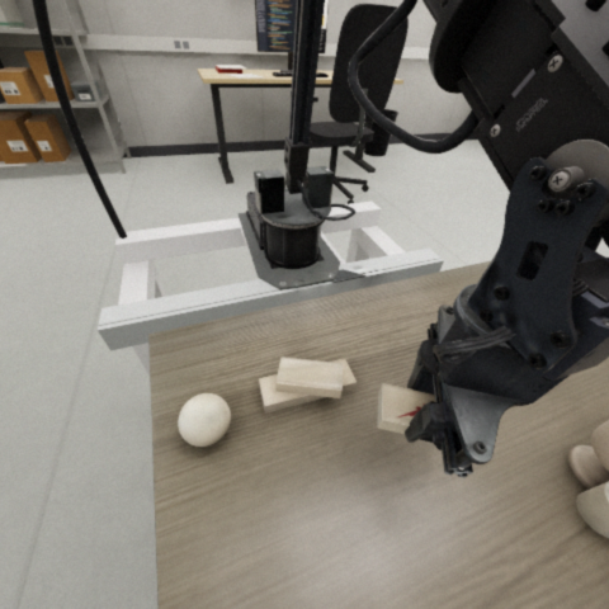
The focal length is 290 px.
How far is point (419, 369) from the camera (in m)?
0.20
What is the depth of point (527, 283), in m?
0.10
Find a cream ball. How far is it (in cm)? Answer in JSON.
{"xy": [199, 415], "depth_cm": 22.3}
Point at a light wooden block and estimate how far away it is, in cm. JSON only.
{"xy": [297, 371], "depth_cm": 26.9}
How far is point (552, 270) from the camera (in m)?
0.09
